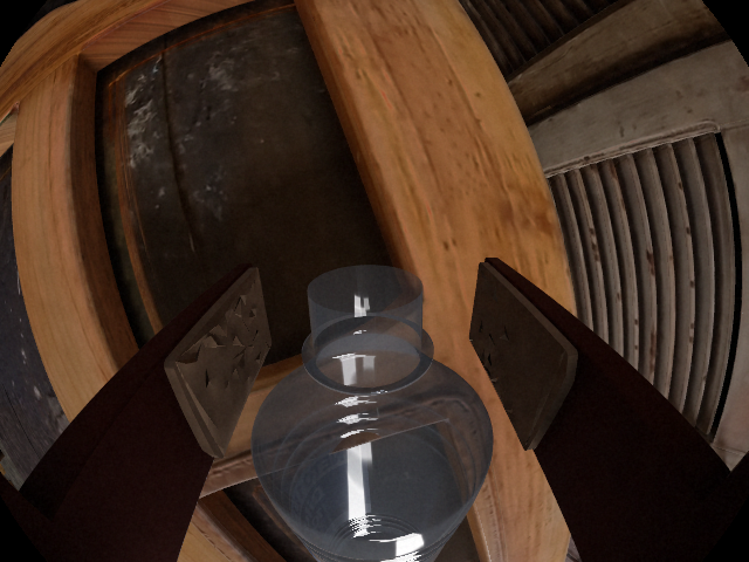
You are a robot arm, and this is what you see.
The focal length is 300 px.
Do you know how far the fingertips are from the spot at pixel [344, 183] (millimeters)? 125 mm
Q: lateral offset of the spot at pixel [97, 336] from the end effector's fingertips. In millimeters, please. 149 mm left
how far ahead of the gripper tips is the spot at pixel [97, 336] along its axis
In millimeters, please. 29 mm
For a straight-on approach to the spot at pixel [556, 512], what lateral and vertical repositioning does the gripper need first (millimeters)? 176 mm right and 241 mm down
Along the gripper's axis, how far is the spot at pixel [556, 512] ahead of the jaws (millimeters)? 16 mm
